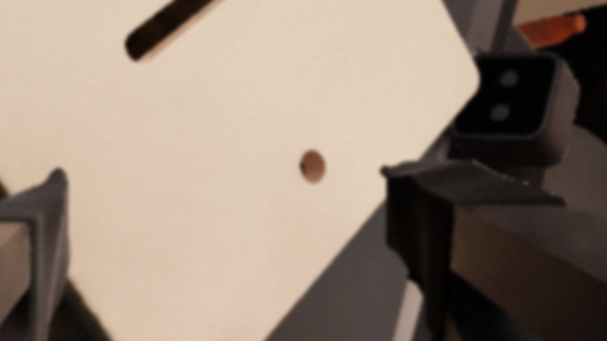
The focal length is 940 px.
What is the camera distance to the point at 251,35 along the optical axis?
23.3 cm

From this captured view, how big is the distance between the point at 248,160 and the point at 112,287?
0.05 m

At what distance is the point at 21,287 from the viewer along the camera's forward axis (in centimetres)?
12.0

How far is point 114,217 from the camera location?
20.2 centimetres

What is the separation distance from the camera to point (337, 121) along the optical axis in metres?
0.25

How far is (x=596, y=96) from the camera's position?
1686 mm

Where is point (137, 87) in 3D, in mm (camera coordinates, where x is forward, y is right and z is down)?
(209, -38, -19)

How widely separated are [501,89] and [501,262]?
0.34 m

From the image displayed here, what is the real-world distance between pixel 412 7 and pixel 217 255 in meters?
0.10

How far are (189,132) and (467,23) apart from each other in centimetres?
28.2

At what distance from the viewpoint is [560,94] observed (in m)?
0.43

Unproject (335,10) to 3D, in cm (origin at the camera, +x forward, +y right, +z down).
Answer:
(25.4, 0.8, -4.3)

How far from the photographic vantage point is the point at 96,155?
200 mm

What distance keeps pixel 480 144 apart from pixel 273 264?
0.737 feet

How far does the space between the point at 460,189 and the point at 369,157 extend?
4.94 inches

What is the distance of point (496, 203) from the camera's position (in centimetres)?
12.8

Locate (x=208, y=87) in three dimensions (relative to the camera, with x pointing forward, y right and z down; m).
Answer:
(0.222, -0.023, -0.020)

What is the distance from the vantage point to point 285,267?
0.770 feet
